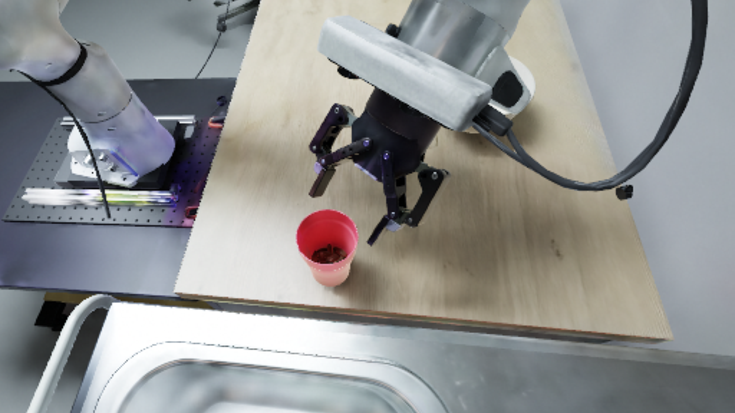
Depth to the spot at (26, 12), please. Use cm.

~37.1 centimeters

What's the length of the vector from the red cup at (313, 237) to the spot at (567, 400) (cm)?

~35.7 centimeters

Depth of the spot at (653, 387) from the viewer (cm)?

~44.6 centimeters

